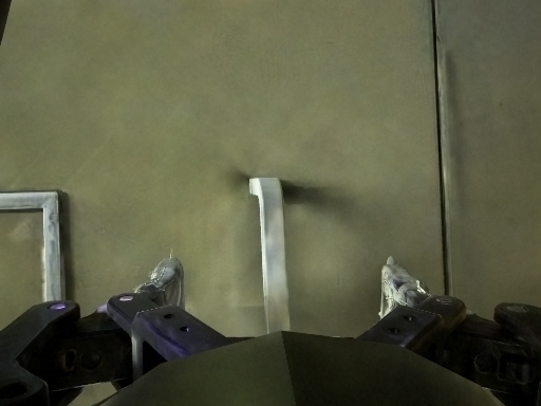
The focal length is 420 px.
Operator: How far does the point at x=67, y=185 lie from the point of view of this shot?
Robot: approximately 18.6 centimeters
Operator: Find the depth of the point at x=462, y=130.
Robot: approximately 21.8 centimeters
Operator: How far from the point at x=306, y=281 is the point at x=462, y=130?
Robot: approximately 11.4 centimeters
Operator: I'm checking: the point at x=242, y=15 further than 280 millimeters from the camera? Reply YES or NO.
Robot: NO
